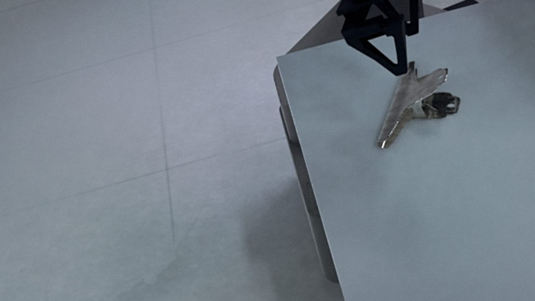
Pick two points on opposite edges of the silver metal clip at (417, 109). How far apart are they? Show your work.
Real span ≈ 6.9 cm
Edges: (392, 100), (442, 118)
Apparent span = √((442 − 392)² + (118 − 100)²) = 53 px
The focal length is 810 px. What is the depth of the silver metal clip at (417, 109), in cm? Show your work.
Depth = focal length × real span ÷ apparent span = 810 × 6.9 ÷ 53 = 105.5 cm
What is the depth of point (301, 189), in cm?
174.8
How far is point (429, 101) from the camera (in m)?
1.015
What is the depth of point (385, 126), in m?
0.977
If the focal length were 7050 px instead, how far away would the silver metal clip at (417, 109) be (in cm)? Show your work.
Depth = focal length × real span ÷ apparent span = 7050 × 6.9 ÷ 53 = 917.8 cm
